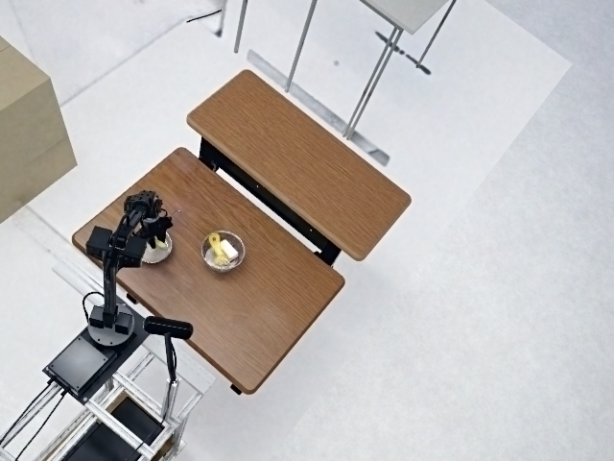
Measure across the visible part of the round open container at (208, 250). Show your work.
Physical size ≈ 11.3 cm
Edges: (207, 235), (237, 265)
Apparent size = √((237 − 207)² + (265 − 235)²) = 42 px
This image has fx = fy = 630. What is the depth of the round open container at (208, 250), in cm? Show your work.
Distance = focal length × physical size / apparent size = 630 × 11.3 / 42 = 169.5 cm
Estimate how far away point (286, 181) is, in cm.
166.7
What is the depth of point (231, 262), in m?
1.669
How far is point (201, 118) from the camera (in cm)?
169.6
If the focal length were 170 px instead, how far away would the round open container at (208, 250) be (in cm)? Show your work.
Distance = focal length × physical size / apparent size = 170 × 11.3 / 42 = 45.7 cm
